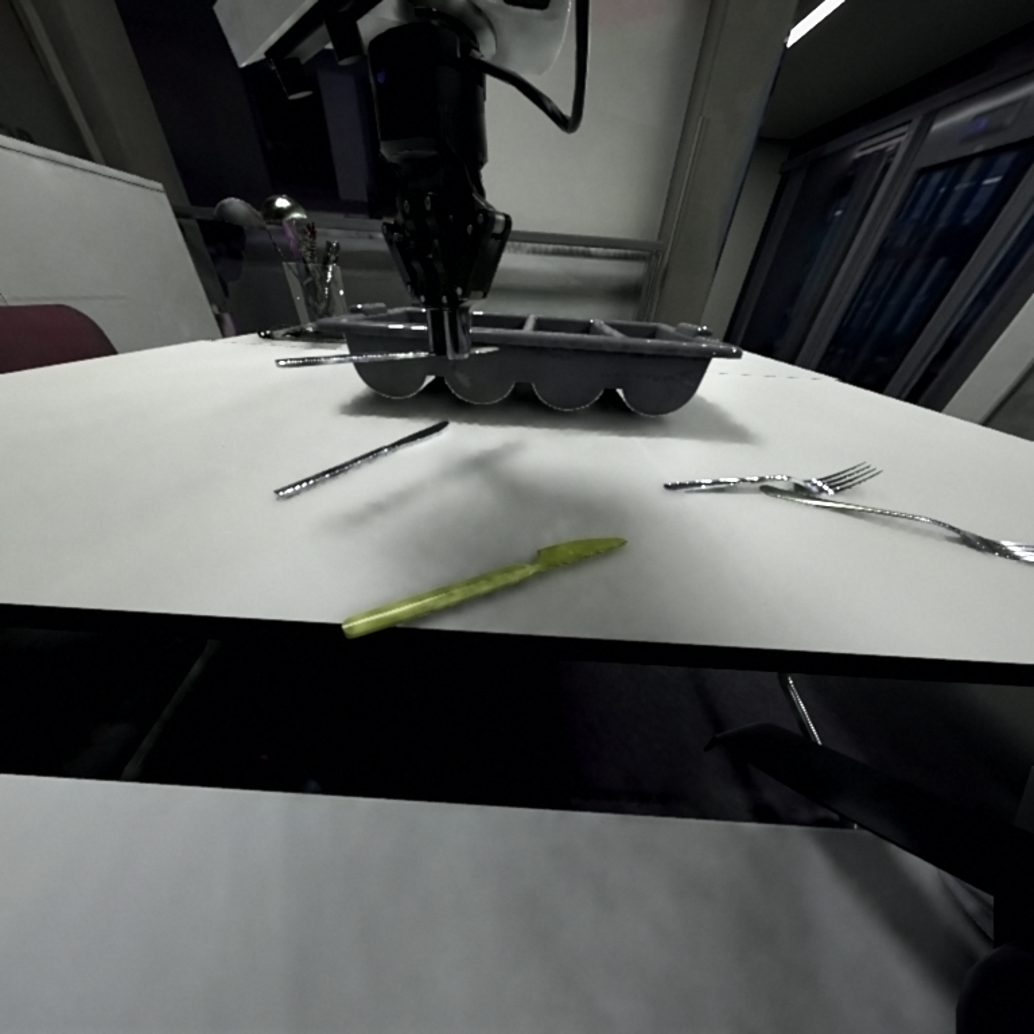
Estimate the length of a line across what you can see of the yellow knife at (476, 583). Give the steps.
Actual span ≈ 16.9 cm
Edge pixels: (343, 631), (606, 538)
Apparent span = √((606 − 343)² + (631 − 538)²) = 279 px
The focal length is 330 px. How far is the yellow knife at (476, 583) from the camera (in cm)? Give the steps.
Depth = focal length × actual span / apparent span = 330 × 16.9 / 279 = 20.0 cm
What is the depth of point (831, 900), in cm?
8.9
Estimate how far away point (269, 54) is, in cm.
18.8
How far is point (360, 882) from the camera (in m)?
0.088
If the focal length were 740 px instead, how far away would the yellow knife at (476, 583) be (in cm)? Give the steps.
Depth = focal length × actual span / apparent span = 740 × 16.9 / 279 = 44.8 cm
